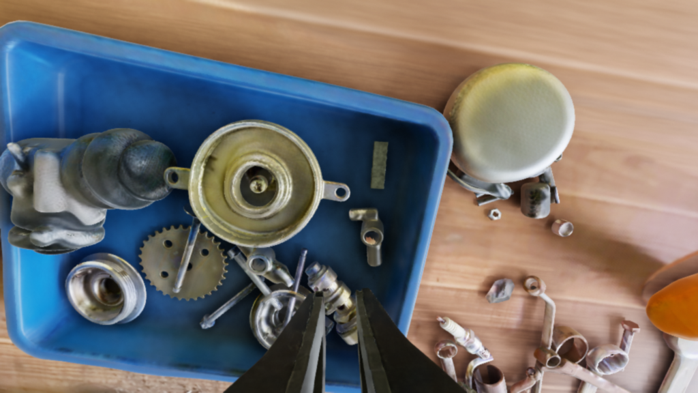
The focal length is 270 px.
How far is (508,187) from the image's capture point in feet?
0.571

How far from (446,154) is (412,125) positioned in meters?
0.028

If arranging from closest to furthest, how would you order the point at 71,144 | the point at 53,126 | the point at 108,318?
the point at 71,144, the point at 53,126, the point at 108,318

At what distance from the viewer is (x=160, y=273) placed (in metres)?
0.183

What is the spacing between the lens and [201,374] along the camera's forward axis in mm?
168

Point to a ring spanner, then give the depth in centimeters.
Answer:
(557, 338), 20.8 centimeters

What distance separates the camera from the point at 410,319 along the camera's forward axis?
167mm

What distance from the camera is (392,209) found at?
181mm

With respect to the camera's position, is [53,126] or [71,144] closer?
[71,144]

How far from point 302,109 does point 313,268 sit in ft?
0.332

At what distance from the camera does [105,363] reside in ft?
0.541

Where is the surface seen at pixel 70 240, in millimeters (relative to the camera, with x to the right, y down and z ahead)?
(-147, 23, 140)

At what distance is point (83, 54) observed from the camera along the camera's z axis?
5.75 inches

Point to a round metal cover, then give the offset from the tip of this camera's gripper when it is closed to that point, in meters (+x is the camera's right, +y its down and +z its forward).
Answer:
(502,145), offset (0.087, -0.067, 0.050)

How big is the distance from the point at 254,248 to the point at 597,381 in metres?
0.284

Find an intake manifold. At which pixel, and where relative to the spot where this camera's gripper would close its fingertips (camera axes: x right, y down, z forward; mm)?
[51,209], offset (-142, -32, 34)

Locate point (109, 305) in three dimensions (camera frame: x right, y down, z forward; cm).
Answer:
(-16.3, 7.4, 18.1)

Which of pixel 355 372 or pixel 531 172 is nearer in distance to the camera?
pixel 531 172

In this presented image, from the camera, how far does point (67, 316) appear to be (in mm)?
180

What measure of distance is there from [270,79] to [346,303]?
14.1 cm
